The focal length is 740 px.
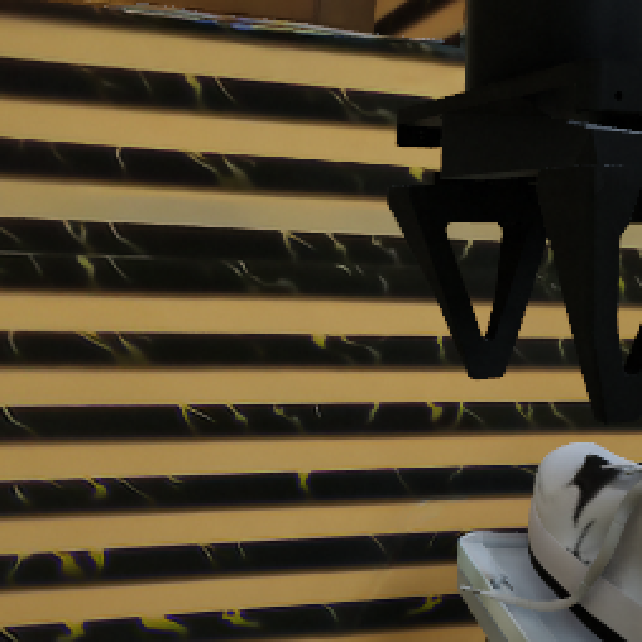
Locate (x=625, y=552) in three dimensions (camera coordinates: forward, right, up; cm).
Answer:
(44.8, 17.1, -12.9)

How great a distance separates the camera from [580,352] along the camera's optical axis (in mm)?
223

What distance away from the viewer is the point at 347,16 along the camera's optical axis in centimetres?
76.4

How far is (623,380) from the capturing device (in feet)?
0.741

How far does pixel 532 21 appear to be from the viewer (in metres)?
0.221

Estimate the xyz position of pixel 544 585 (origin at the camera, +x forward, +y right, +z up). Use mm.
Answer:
(509, 143, -169)

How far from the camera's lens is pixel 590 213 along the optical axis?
0.640ft

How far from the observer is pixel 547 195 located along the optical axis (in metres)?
0.205

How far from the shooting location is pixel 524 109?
21.4 centimetres

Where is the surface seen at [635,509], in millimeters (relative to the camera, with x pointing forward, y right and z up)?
(445, 176, -104)

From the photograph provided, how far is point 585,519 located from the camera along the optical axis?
0.481 metres

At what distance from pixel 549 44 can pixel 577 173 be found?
0.052m

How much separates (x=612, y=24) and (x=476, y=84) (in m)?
0.042

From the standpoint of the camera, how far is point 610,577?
1.448ft
